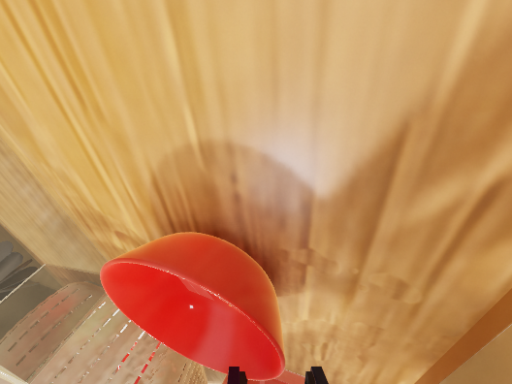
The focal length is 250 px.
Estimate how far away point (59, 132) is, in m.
0.115
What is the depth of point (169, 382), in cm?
19.0
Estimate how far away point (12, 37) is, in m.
0.091
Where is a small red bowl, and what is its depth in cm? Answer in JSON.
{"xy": [194, 320], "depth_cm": 14.7}
